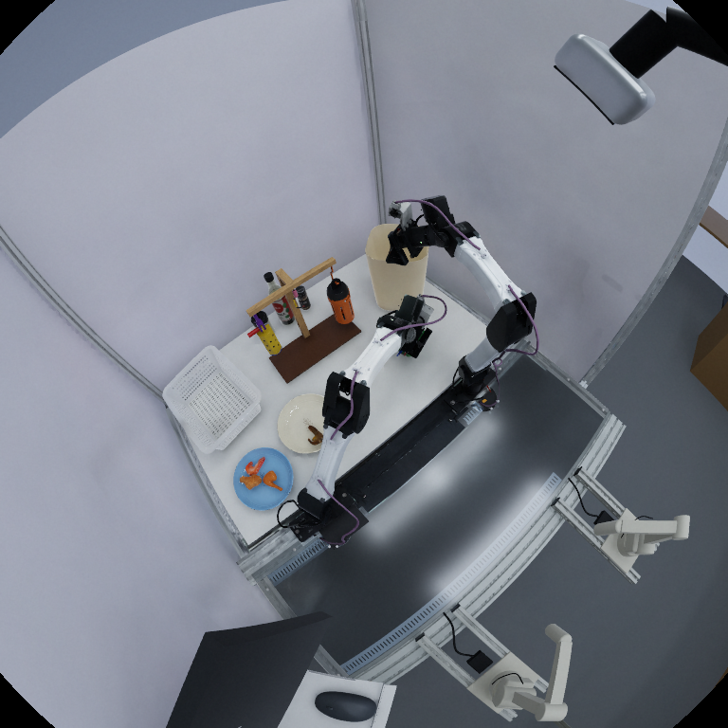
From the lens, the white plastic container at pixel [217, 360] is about 1151 mm away.
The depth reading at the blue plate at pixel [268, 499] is 913 mm.
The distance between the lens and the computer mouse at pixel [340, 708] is 324 mm.
